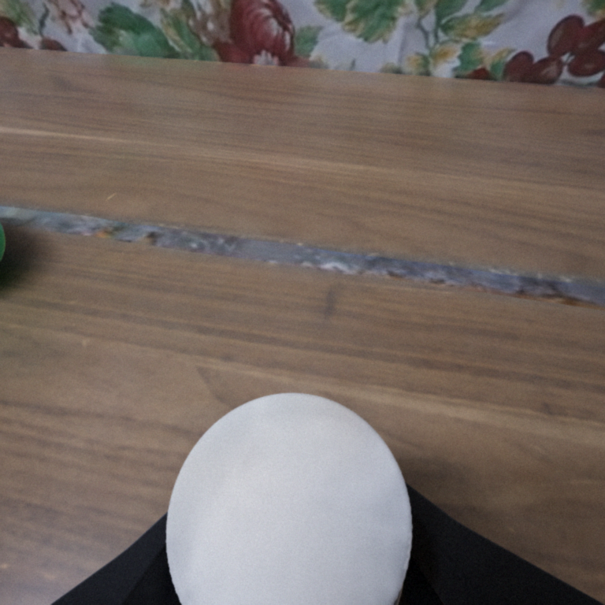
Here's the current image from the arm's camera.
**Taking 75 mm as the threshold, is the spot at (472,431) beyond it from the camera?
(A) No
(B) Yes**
(B) Yes

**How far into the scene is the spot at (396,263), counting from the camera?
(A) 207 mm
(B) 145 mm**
(A) 207 mm

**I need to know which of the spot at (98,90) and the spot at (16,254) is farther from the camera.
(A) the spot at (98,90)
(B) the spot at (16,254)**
(A) the spot at (98,90)

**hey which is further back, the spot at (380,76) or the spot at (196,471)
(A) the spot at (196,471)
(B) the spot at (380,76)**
(B) the spot at (380,76)

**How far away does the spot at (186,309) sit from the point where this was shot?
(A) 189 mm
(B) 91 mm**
(A) 189 mm

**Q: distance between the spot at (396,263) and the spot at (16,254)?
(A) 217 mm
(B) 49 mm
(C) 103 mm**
(A) 217 mm

